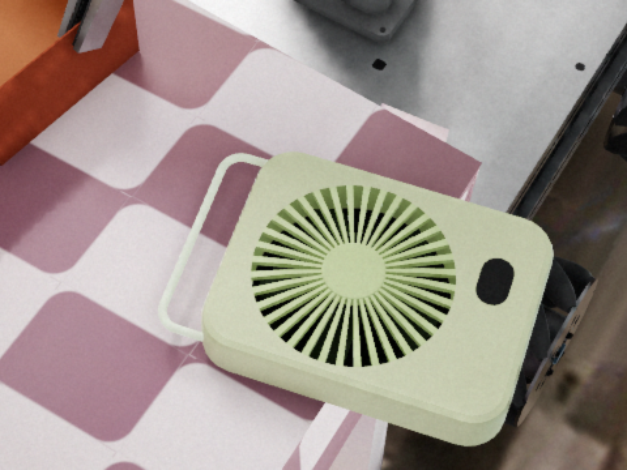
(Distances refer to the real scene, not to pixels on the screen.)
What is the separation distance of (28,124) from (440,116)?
2.048 ft

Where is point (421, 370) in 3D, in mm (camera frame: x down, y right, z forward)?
(73, 58, 828)

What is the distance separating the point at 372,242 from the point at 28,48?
10.47 inches

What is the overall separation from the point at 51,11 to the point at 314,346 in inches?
11.84

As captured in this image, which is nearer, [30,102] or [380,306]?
[380,306]

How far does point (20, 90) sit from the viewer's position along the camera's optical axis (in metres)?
0.89

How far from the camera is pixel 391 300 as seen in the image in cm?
84.6

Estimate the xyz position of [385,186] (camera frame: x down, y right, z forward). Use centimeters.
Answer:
(-2.8, 4.2, 88.3)

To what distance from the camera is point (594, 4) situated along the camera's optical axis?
5.042ft

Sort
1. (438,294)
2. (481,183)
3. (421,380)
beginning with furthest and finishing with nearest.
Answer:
(481,183) > (438,294) > (421,380)

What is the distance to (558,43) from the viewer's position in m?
1.51

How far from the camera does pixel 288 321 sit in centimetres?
83.8

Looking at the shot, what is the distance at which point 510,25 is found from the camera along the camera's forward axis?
1522 mm

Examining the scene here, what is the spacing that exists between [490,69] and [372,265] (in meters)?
0.68

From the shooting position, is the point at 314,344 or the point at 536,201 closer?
the point at 314,344

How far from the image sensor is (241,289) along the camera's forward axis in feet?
2.79

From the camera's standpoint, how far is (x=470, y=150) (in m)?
1.45
